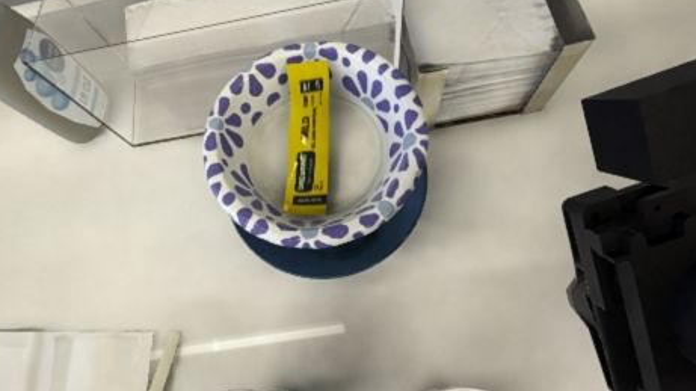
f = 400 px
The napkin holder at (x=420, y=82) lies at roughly 33 cm from the camera.
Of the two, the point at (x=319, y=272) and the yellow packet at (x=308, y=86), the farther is the point at (x=319, y=272).
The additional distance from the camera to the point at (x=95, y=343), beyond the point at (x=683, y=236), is 22 cm.
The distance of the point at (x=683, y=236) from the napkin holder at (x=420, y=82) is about 22 cm.
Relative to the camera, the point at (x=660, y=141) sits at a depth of 11 cm.
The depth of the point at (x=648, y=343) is 17 cm.
